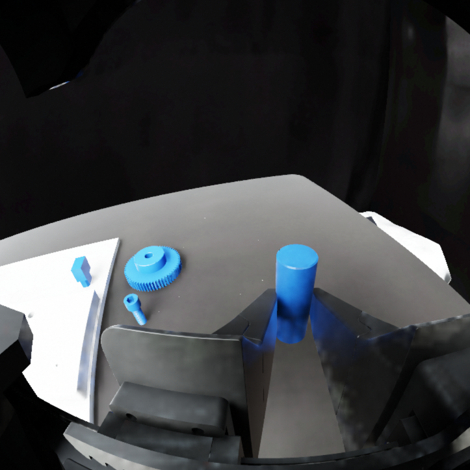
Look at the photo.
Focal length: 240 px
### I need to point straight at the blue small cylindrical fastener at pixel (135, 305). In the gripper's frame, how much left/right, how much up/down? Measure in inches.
Move 4.4 in to the left and 1.4 in down.

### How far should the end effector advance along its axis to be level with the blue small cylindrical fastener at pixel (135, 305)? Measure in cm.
Roughly 4.5 cm ahead of the tips.

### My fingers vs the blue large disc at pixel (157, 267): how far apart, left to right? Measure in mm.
Maybe 119 mm to the left.

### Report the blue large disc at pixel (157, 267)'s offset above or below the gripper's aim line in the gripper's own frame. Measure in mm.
Shift 28 mm down.

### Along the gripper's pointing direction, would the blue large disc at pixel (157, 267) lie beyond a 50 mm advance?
Yes.

